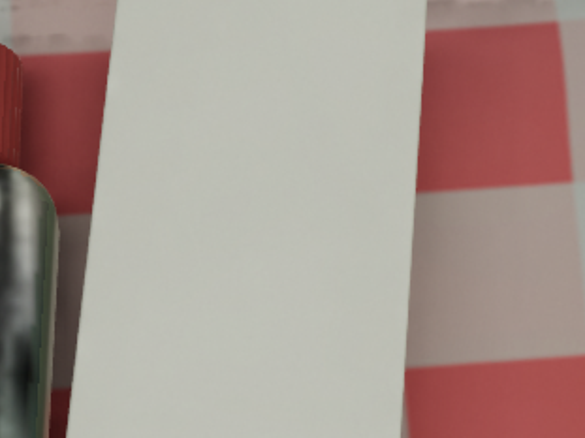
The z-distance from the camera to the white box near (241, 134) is 56.9 cm.
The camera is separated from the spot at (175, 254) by 55.8 cm.
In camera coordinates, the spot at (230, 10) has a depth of 58.1 cm.
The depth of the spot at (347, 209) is 56.2 cm.
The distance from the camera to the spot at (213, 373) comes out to 54.7 cm.
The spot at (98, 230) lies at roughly 56.0 cm from the camera.
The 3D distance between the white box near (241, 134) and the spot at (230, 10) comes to 2.8 cm.
